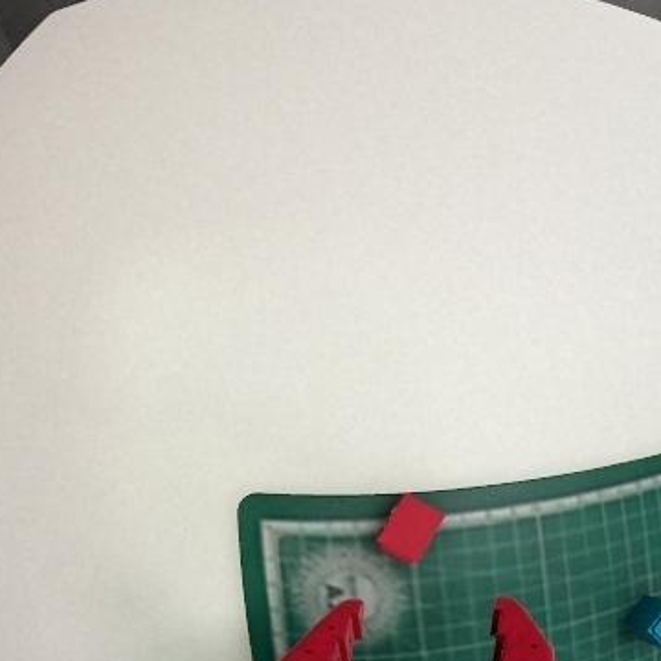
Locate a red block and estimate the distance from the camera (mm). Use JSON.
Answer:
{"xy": [406, 522], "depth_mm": 131}

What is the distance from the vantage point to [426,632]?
0.129 meters

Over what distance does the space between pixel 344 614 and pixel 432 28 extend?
1.222 feet

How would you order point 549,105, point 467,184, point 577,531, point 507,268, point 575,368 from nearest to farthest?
point 577,531, point 575,368, point 507,268, point 467,184, point 549,105

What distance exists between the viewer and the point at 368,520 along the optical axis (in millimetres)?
148

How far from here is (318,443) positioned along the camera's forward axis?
0.164 metres

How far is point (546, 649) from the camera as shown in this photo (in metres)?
0.069

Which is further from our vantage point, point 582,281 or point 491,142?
point 491,142

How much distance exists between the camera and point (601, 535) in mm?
134

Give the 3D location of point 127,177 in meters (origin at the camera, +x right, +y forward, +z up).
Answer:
(-0.126, 0.227, 0.087)

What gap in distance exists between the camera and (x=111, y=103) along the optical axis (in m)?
0.261

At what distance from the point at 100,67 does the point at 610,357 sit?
429 millimetres

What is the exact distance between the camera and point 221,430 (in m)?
0.168

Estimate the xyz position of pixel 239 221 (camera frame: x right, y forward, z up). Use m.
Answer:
(-0.047, 0.207, 0.053)

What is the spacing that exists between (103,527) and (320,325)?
0.434 ft

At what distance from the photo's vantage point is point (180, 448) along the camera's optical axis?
0.167 metres

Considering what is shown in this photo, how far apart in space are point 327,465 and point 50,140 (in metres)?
0.298

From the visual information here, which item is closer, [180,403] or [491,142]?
[180,403]
